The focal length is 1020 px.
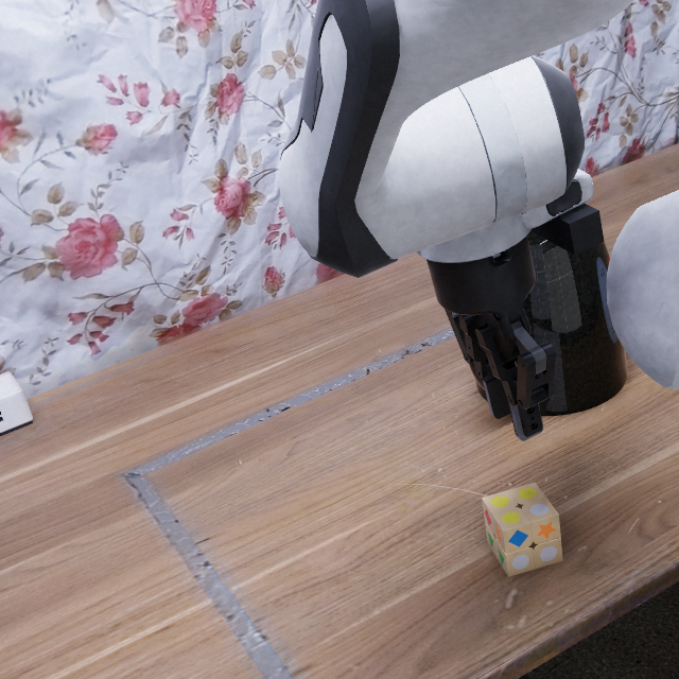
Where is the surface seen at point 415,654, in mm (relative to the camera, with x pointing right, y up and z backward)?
(59, -244, -795)

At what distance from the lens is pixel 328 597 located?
2.851 feet

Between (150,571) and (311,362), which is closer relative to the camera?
(150,571)

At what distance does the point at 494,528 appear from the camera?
0.856 m

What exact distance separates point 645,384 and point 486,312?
16.24 inches

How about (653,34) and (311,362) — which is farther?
(653,34)

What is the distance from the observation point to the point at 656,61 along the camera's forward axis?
1.675m

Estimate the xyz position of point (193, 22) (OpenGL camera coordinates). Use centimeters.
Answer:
(-17.1, 37.1, -120.1)

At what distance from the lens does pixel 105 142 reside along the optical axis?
118.2cm

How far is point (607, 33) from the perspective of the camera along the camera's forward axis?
1.586m

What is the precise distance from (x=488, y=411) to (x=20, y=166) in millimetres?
584

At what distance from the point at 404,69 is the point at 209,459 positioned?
2.384 feet

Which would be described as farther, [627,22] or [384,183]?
[627,22]

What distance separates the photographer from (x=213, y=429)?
114.8 centimetres

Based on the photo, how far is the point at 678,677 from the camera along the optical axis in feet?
5.928

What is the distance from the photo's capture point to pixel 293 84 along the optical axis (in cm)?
132.5

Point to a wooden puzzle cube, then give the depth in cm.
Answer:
[520,541], 84.0 cm

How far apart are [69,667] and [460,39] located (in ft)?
2.126
